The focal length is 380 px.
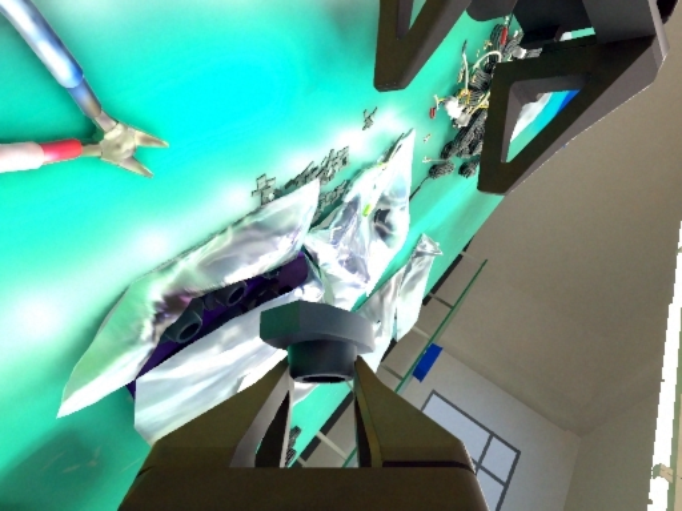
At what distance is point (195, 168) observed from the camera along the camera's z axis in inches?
10.48

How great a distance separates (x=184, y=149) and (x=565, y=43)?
222mm

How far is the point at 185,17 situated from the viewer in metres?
0.207

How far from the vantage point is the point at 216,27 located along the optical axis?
0.737ft

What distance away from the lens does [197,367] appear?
301 mm

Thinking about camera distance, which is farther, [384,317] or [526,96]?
[384,317]

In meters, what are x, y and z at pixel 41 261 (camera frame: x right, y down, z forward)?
(-0.167, 0.003, 0.212)

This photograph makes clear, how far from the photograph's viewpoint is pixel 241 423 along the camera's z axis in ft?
0.303

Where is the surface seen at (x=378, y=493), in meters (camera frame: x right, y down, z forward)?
(0.007, 0.046, 0.073)

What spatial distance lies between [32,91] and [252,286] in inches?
10.60

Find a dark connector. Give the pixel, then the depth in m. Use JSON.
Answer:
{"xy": [305, 332], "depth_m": 0.130}

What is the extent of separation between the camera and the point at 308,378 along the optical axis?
0.491ft

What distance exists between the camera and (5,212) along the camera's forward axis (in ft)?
0.607

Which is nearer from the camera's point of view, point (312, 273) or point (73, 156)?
point (73, 156)

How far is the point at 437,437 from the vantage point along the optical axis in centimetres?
8.6

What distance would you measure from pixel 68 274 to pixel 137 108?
0.108 meters

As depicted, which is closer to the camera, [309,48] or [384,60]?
[384,60]

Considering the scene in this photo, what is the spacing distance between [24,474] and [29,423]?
0.181 ft
